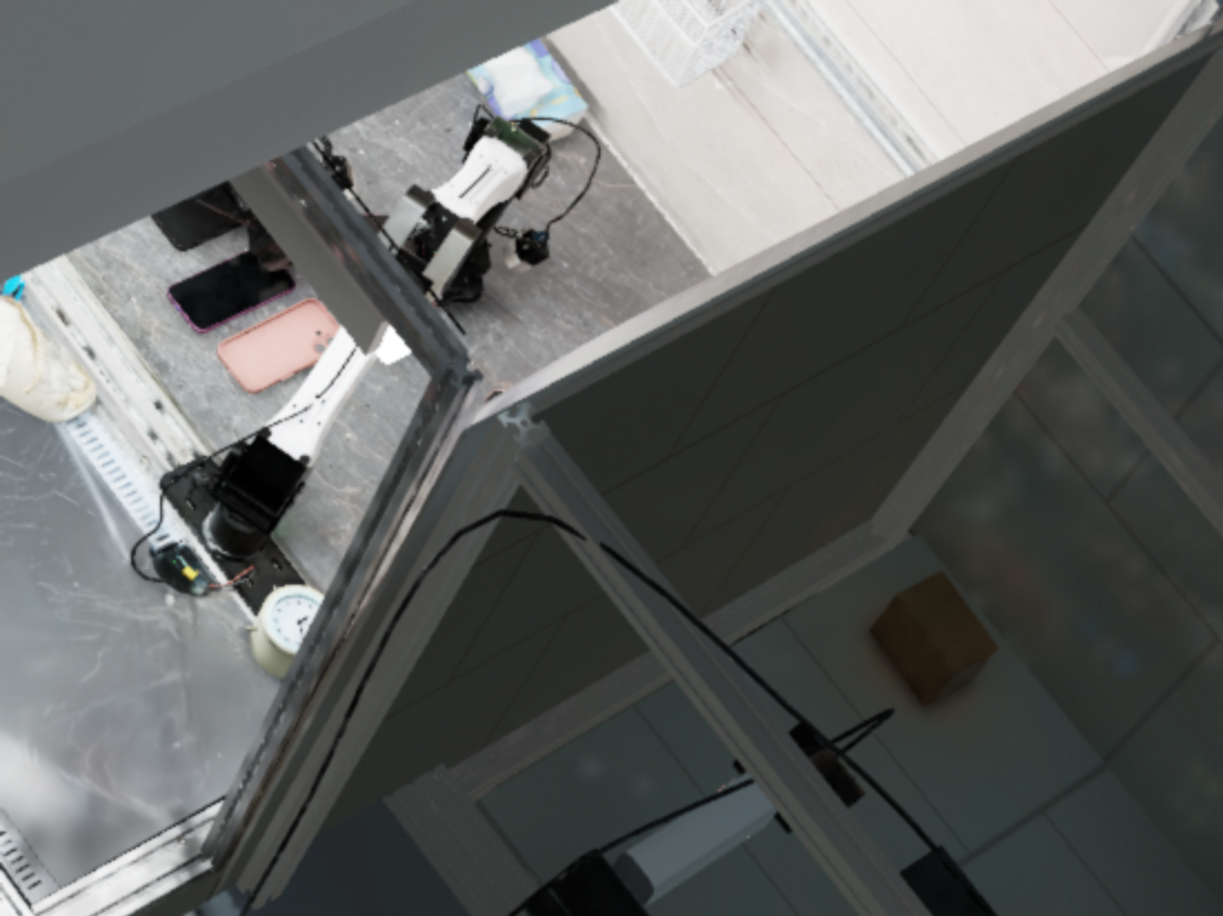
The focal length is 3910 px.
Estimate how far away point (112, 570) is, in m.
4.321
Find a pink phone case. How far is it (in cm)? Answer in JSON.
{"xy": [281, 350], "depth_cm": 454.6}
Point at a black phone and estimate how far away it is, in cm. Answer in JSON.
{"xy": [227, 279], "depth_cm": 456.4}
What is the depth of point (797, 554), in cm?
466.5
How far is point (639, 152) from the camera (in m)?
4.867
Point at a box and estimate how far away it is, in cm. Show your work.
Location: (906, 630)
Opposite edges: (894, 666), (971, 610)
Size in pixels = √((971 − 894)² + (666 − 610)²) = 95 px
Real size ≈ 11.5 cm
Depth = focal length × real size / size in pixels = 3910 × 11.5 / 95 = 473.3 cm
